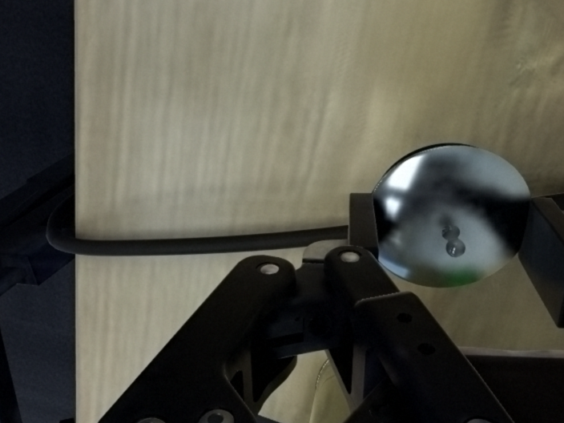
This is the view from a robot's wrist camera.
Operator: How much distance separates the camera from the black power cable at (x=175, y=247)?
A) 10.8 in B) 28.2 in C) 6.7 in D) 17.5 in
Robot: A) 10.8 in
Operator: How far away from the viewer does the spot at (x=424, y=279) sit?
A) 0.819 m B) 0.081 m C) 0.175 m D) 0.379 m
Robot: C) 0.175 m
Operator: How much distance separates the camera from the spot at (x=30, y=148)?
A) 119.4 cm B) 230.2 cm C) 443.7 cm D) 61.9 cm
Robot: A) 119.4 cm
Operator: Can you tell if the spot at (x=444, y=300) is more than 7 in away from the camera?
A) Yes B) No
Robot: A) Yes
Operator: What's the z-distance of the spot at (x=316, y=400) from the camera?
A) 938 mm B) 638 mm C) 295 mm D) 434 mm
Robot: C) 295 mm
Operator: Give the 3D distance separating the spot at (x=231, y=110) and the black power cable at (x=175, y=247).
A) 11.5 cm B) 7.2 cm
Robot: B) 7.2 cm
